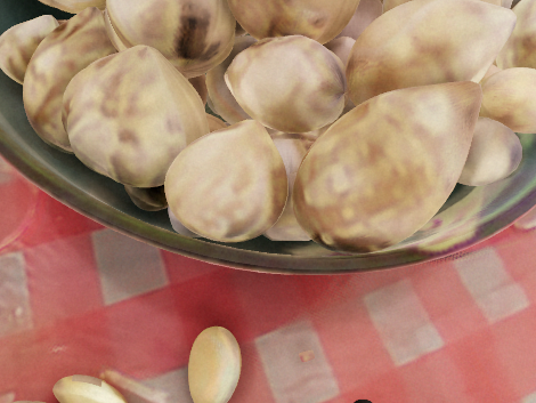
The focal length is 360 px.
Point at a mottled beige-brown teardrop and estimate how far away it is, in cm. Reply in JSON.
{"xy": [359, 187], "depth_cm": 9.0}
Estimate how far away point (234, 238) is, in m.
0.101
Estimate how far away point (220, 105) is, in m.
0.149
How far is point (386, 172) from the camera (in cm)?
8.8
